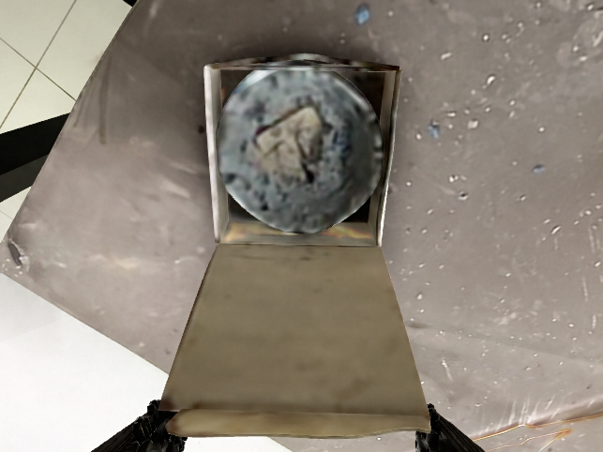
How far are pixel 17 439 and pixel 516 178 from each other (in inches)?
10.45

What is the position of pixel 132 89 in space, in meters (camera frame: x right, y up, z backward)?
(-0.054, 0.043, -0.121)

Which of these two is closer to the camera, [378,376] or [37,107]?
[378,376]

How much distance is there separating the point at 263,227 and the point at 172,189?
3.5cm

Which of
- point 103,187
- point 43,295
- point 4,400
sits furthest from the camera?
point 4,400

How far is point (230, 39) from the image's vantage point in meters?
0.115

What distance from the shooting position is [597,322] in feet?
0.517

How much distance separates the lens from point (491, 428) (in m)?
0.185

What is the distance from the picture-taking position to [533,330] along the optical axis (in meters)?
0.160

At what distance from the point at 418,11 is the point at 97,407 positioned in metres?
0.216

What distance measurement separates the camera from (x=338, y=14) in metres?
0.112

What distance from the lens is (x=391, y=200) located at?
136mm

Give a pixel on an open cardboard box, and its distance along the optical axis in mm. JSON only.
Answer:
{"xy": [248, 373], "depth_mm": 83}

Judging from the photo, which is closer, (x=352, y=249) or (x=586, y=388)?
(x=352, y=249)

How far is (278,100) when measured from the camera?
0.115 metres

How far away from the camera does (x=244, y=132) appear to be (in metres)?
0.118

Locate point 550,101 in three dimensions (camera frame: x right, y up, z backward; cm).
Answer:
(7.7, 3.8, -12.1)

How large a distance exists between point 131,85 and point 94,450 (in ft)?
0.332

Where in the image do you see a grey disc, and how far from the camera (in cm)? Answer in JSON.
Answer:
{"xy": [306, 153], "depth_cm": 12.6}
